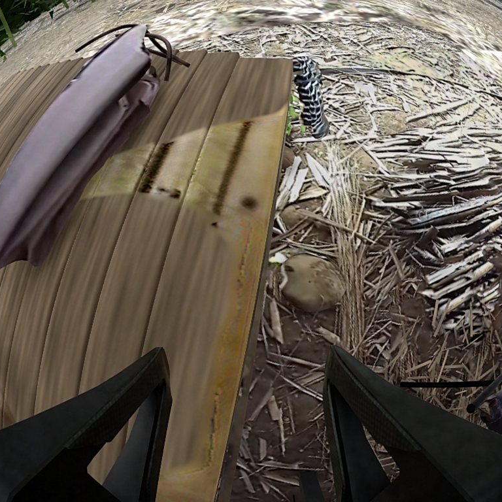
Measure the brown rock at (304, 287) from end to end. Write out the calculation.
Physical span ≈ 16.0 cm
Opposite edges: (289, 303), (331, 261)
Apparent span = √((331 - 289)² + (303 - 261)²) = 59 px
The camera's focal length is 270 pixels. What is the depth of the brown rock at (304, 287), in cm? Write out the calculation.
Depth = focal length · physical span / apparent span = 270 · 16.0 / 59 = 73.2 cm
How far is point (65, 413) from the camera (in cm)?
4.4
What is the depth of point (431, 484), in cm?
2.6
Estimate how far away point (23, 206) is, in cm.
15.3
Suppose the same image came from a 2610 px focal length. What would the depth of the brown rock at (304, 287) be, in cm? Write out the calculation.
Depth = focal length · physical span / apparent span = 2610 · 16.0 / 59 = 707.8 cm
